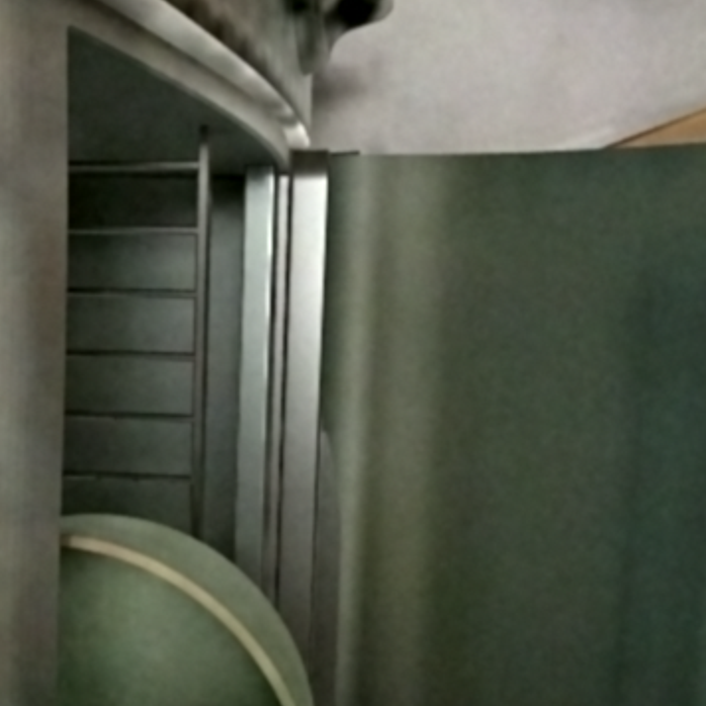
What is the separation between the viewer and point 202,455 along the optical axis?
233mm

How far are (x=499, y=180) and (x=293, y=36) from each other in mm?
78

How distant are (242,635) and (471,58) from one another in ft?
0.779

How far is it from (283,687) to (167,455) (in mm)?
151

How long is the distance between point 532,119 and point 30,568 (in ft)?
0.820

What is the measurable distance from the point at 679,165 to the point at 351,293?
103 mm

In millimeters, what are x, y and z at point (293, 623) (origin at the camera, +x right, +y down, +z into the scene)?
(-20, 93, 292)

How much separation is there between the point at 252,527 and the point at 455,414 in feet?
0.250

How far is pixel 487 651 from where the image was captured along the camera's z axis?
287 mm

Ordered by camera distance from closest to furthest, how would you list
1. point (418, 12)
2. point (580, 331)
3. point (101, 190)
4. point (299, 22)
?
point (299, 22), point (580, 331), point (101, 190), point (418, 12)

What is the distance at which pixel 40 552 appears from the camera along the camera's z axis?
0.149 m

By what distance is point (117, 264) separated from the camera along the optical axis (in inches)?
11.95

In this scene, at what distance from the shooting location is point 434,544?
11.44 inches

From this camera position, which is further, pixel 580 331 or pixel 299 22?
pixel 580 331

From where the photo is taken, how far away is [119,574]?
0.723ft

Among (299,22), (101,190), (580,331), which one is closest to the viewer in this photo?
(299,22)

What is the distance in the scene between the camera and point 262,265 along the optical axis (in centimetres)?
28.0

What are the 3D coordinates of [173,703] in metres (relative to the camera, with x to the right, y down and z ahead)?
(-0.047, 0.092, 0.220)

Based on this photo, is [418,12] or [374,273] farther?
[418,12]

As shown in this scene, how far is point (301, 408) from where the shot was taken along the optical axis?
0.954 ft

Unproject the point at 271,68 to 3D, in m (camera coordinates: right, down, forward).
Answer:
(-0.021, -0.071, 0.225)

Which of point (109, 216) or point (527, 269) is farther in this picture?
point (109, 216)

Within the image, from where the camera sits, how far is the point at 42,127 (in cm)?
14.6
